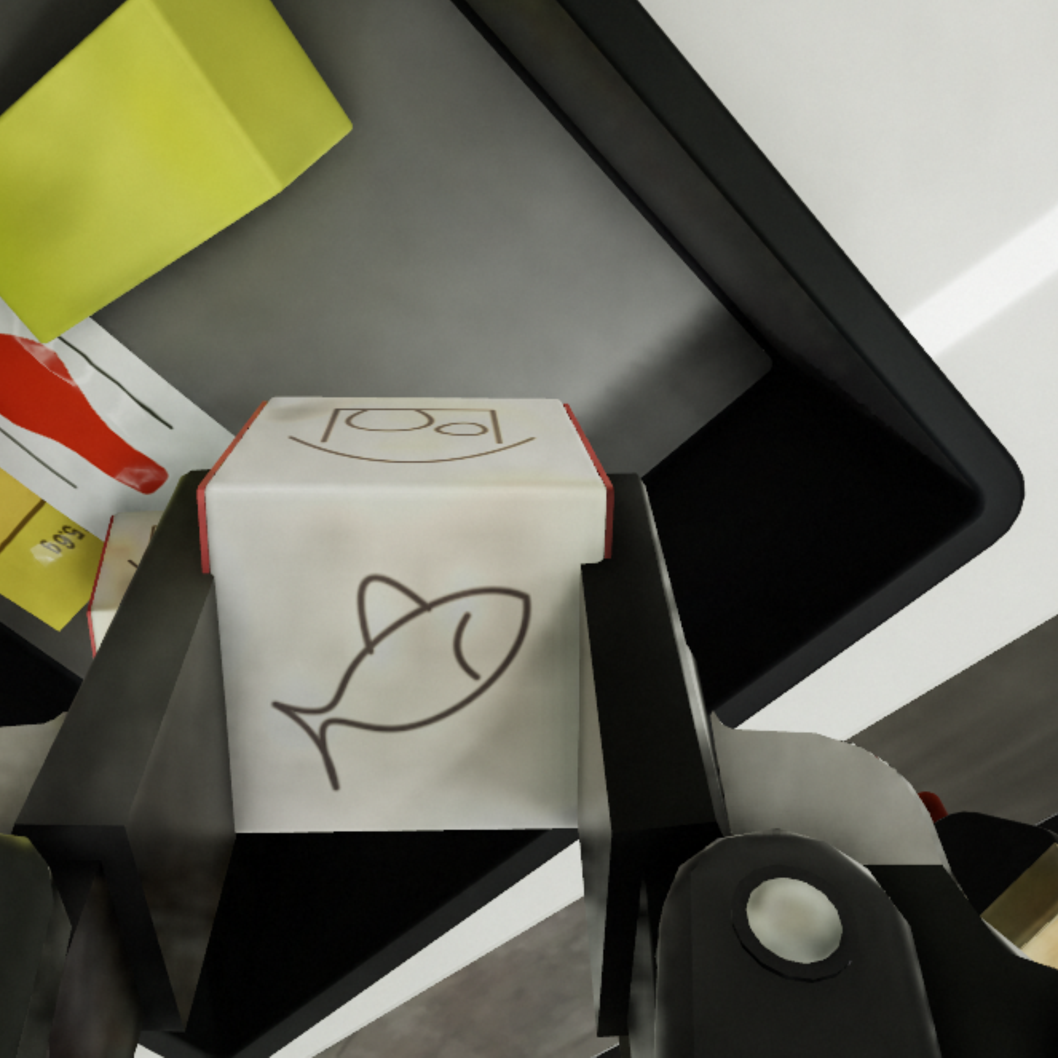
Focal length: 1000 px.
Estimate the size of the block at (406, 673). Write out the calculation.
Real size ≈ 3.8 cm
Endpoints: (406, 397), (406, 829)
Size in pixels = 829 - 397 = 432 px
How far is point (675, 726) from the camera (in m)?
0.061
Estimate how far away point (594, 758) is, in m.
0.065
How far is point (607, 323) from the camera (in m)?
0.172
